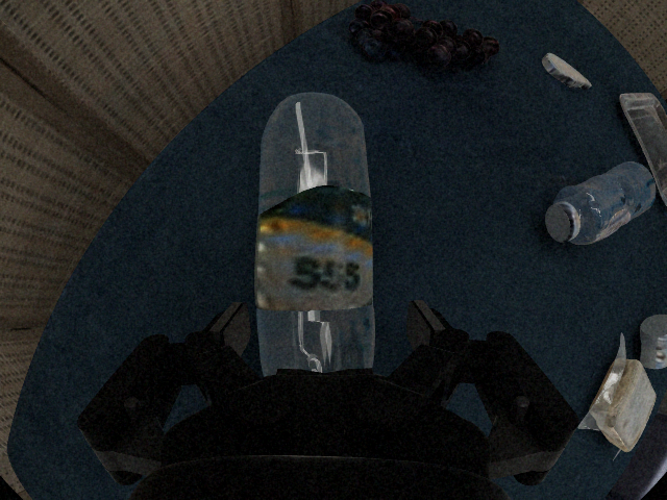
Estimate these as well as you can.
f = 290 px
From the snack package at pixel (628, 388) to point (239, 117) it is 44.4cm.
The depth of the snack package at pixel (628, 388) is 14.9cm.
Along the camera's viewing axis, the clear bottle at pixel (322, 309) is 12.9cm out.
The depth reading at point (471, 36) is 19.8cm.
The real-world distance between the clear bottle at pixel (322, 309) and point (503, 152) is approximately 21.2cm.
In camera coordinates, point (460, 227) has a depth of 20.4cm.
